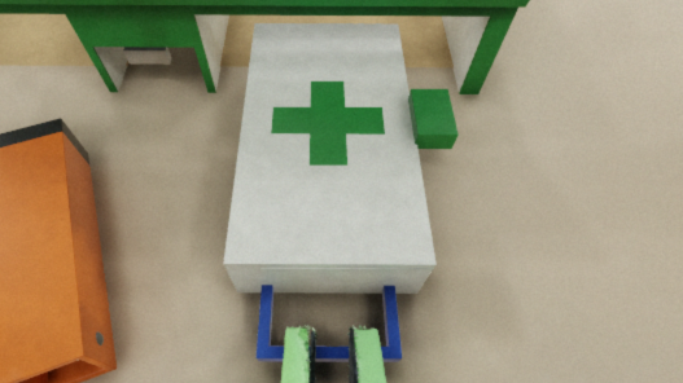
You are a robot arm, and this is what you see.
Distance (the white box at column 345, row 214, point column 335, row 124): 40 mm
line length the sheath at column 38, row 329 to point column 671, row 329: 215 mm
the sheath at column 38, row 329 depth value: 117 mm
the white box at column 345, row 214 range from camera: 140 mm
